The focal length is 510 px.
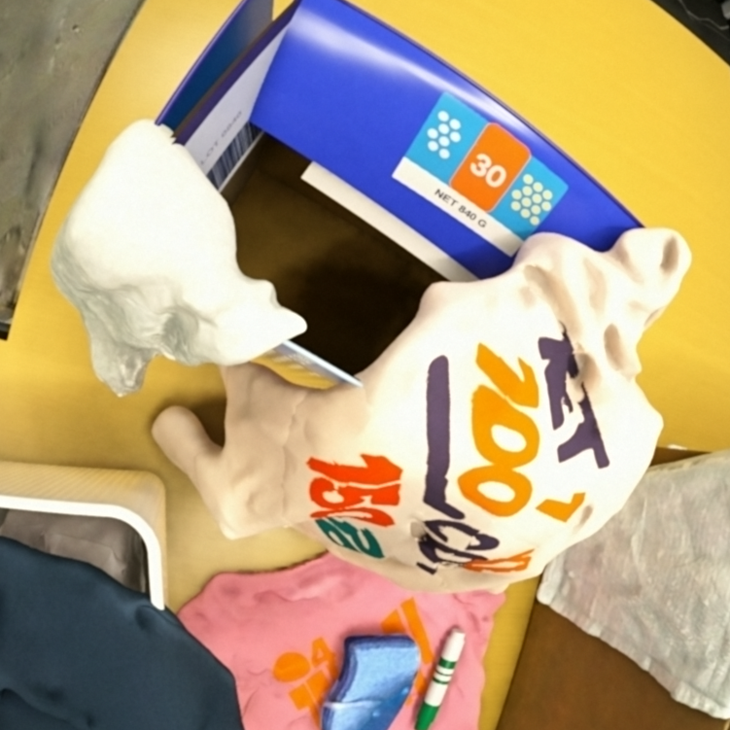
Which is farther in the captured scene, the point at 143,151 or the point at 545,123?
the point at 545,123

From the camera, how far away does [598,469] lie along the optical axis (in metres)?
0.20

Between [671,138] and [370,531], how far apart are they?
0.70 meters

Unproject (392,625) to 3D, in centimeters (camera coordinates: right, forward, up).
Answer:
(2.7, 43.3, -24.3)

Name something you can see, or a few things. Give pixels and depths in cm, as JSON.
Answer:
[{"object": "blue sponge", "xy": [358, 719], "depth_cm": 38.1}, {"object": "green white marker", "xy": [439, 683], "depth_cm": 42.2}, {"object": "navy cloth", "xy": [136, 705], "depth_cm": 20.5}, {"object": "white rag", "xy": [707, 526], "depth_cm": 29.6}]

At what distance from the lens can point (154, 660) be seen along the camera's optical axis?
0.21 meters

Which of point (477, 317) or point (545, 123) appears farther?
point (545, 123)

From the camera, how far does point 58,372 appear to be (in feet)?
1.20

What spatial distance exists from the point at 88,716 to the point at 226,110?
319 mm

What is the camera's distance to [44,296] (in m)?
0.36

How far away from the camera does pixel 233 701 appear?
0.25 metres

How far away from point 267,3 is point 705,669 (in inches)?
19.79

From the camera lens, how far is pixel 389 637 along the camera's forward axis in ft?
1.35

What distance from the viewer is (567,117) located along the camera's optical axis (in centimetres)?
53.6

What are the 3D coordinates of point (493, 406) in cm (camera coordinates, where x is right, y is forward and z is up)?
(4.9, 18.9, -1.6)

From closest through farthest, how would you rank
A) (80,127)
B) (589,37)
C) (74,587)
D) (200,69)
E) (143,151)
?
1. (143,151)
2. (200,69)
3. (74,587)
4. (80,127)
5. (589,37)

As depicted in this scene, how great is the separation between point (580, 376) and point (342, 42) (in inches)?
7.68

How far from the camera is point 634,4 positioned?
2.017ft
